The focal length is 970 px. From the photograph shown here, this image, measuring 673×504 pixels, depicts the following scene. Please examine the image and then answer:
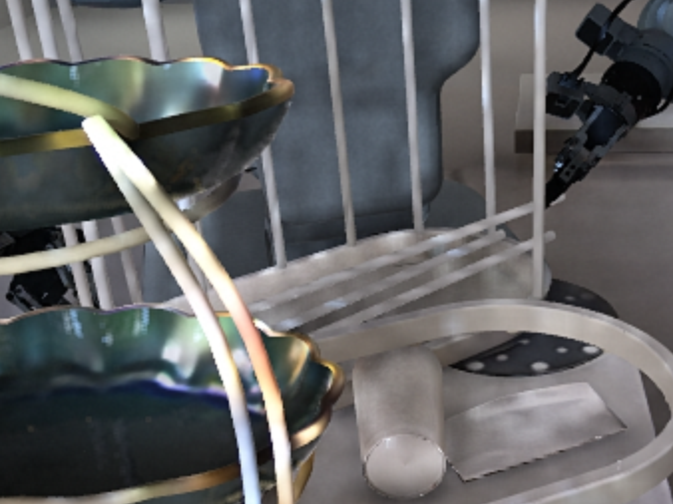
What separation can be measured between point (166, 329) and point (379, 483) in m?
0.259

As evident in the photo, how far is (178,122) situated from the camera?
0.286 m

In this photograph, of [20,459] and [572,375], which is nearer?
[20,459]

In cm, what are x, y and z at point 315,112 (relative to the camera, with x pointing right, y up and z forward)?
(-2.1, 14.9, 106.6)

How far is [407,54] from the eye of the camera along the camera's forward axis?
3.202 feet

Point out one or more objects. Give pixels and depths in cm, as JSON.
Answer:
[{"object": "white cup", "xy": [391, 447], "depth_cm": 66.8}, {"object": "tiered dark green stand", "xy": [136, 182], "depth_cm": 27.2}]

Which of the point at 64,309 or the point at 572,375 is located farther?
the point at 572,375

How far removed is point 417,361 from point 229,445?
33.1cm

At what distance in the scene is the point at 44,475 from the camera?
41.3cm

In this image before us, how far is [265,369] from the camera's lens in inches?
11.74

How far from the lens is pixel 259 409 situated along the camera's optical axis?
1.456ft

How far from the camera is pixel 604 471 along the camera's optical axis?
1.796ft

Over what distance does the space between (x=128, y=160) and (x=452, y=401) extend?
56.9cm

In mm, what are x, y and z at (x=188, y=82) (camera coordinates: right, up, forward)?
(-57, 65, 390)

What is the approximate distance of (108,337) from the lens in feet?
1.609

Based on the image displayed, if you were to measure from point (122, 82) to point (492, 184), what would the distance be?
2.111ft

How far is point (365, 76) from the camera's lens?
104.8 cm

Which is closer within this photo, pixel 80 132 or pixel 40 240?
pixel 80 132
